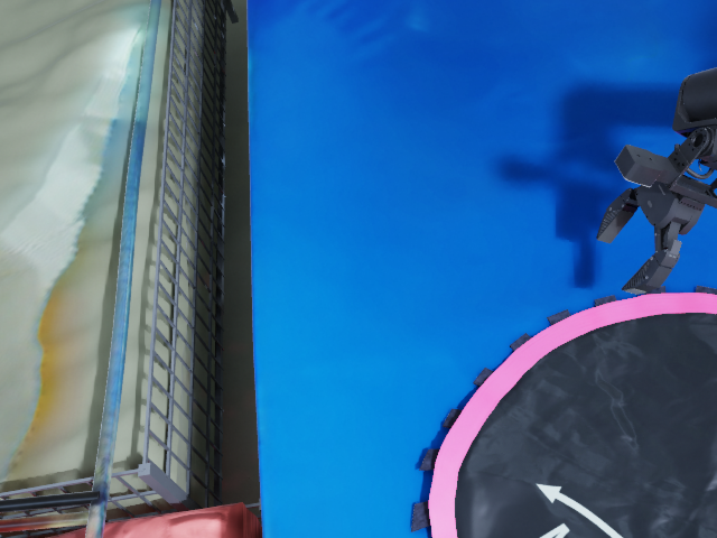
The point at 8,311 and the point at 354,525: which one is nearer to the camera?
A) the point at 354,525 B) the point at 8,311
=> A) the point at 354,525
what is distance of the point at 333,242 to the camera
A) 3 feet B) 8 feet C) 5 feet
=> C) 5 feet
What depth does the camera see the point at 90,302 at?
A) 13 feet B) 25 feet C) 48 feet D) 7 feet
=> D) 7 feet
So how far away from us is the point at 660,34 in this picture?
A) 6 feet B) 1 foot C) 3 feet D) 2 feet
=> A) 6 feet
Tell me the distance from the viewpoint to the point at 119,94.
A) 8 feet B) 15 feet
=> A) 8 feet
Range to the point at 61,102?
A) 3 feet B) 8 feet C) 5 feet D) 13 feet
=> B) 8 feet
